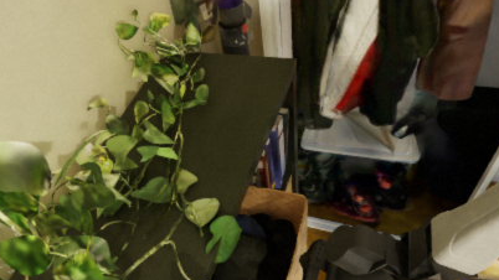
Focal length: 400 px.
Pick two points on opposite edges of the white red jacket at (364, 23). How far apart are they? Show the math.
Actual span ≈ 16.3 cm
Endpoints: (338, 17), (384, 29)
Span in pixels = sqrt((384 - 338)^2 + (29 - 17)^2) = 48 px
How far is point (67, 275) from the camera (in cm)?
59.2
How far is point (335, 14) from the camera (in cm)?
148.4
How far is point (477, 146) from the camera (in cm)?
207.5
